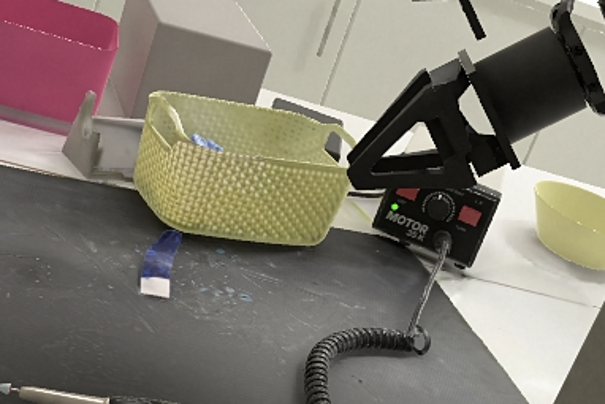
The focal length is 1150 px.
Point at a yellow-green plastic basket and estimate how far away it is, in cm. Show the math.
Pixel: (198, 184)
Endpoints: (137, 155), (348, 190)
Size in the image = sqrt((348 - 137)^2 + (190 - 155)^2) = 214 px
Actual size: about 17.7 cm
Distance from the camera = focal length * actual size / size in the image = 1150 * 17.7 / 214 = 95.1 cm
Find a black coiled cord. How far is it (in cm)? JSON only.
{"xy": [369, 341], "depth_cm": 85.9}
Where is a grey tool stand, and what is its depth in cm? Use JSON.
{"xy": [122, 141], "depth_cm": 99.6}
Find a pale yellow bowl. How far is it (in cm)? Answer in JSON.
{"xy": [567, 230], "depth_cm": 120.3}
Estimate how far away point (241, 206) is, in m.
0.929
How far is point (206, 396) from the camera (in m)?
0.730
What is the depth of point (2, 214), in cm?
84.5
